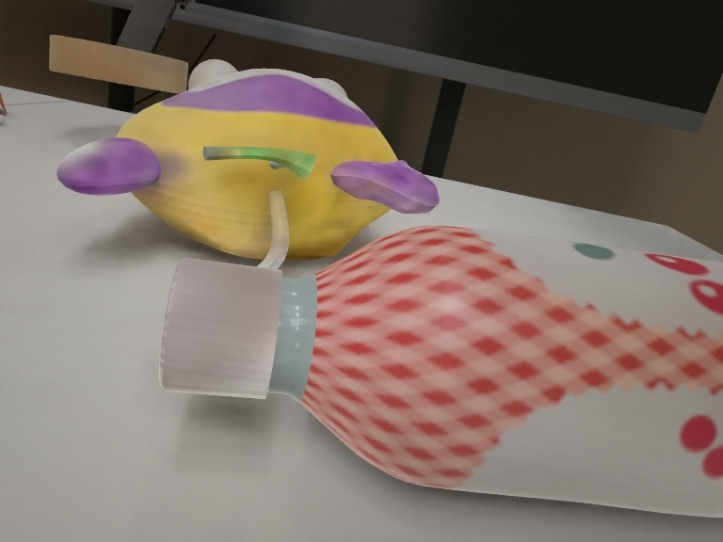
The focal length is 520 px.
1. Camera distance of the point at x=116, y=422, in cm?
About 13 centimeters
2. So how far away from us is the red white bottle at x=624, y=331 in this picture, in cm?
About 11 centimeters
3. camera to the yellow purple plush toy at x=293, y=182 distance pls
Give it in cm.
About 22 centimeters
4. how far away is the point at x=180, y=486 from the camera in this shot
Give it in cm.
About 12 centimeters
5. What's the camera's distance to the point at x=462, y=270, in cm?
About 11 centimeters
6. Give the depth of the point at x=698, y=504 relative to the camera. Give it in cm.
About 12 centimeters
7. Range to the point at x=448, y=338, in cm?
About 10 centimeters
